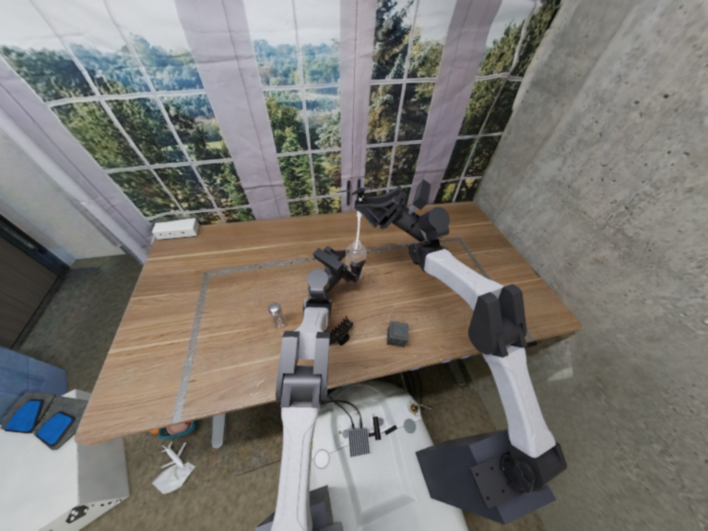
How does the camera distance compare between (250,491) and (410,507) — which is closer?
(410,507)

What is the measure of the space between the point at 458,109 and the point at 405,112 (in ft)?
0.704

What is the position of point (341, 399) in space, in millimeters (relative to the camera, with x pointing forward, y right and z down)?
(1080, -56, 603)

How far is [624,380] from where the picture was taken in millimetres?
744

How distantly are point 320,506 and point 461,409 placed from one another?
1185 mm

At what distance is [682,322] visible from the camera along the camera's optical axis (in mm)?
609

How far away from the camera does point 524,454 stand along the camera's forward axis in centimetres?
47.0

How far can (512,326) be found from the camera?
47.6 centimetres

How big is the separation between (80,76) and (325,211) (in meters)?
0.777

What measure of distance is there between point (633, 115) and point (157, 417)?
1450 millimetres

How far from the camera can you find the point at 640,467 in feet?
2.415

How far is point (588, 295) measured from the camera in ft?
2.652

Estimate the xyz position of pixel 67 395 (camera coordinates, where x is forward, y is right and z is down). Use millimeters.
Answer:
(1071, -1277, 578)

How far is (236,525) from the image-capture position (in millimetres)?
1054

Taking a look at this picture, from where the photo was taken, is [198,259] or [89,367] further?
[89,367]

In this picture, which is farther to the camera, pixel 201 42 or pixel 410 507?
pixel 410 507

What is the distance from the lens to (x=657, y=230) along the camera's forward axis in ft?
2.066
